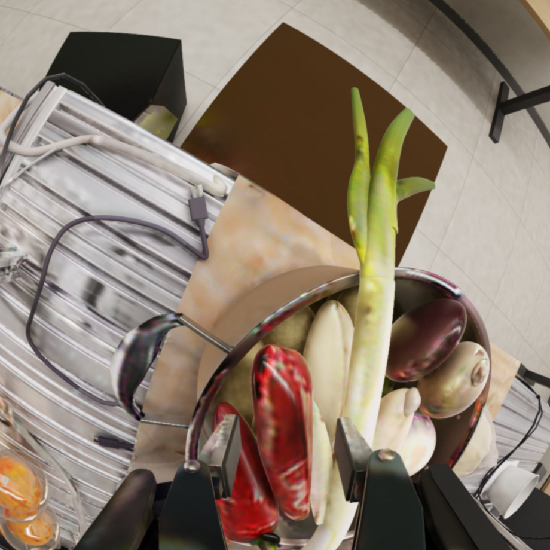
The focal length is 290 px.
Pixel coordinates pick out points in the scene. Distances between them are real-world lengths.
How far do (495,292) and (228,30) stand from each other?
1930 millimetres

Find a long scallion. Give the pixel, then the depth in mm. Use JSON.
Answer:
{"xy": [368, 382], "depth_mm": 138}

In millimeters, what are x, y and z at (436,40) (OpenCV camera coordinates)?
(929, -1376, 1133)

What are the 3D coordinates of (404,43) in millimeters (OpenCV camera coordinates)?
(665, -1220, 1088)

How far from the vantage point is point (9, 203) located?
215 millimetres

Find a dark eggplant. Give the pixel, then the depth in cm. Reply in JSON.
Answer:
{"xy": [434, 327], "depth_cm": 15.9}

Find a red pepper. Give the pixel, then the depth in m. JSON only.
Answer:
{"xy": [290, 424], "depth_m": 0.134}

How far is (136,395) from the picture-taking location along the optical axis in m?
0.268

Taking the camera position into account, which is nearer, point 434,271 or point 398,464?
point 398,464

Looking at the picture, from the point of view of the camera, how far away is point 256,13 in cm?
91.9

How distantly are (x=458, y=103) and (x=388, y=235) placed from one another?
5.548 feet

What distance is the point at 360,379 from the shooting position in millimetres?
140

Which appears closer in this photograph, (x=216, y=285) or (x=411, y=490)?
(x=411, y=490)

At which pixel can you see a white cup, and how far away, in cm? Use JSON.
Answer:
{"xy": [513, 490], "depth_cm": 40.5}

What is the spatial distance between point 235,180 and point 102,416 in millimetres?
293

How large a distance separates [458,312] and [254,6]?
57.05 inches

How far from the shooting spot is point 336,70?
47.4 centimetres

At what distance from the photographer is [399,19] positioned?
3.504 ft

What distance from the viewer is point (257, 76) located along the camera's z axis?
0.444 meters

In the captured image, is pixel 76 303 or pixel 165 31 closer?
pixel 76 303

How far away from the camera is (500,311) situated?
140.8 centimetres

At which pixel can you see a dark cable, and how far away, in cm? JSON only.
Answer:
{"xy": [196, 201], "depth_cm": 25.4}
